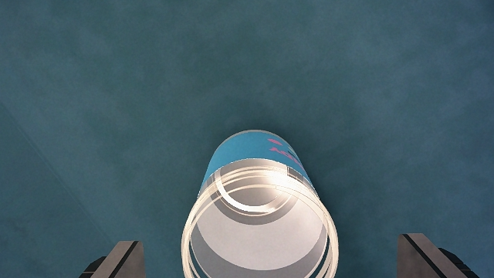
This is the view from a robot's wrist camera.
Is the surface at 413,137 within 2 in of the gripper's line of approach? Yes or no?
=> No
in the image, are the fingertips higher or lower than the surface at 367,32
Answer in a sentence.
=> The fingertips are lower in the image.
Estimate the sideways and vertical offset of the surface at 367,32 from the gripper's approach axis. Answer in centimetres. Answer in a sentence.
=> Move the gripper 5.7 cm to the right and 8.4 cm up.
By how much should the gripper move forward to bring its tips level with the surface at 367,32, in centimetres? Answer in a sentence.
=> Along the tool axis, the surface at 367,32 sits beyond the tool tip by 10.3 cm.
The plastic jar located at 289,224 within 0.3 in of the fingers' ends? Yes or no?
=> No
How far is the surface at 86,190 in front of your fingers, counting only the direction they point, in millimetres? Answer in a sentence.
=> The forward distance from the fingertips along the approach axis to the surface at 86,190 is 102 mm.
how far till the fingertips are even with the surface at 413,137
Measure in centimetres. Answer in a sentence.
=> For the fingertips to be even with the surface at 413,137, the arm must advance 10.5 cm.
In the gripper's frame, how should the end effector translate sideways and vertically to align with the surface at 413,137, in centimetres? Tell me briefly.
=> Shift 8.7 cm to the right and 2.5 cm up.
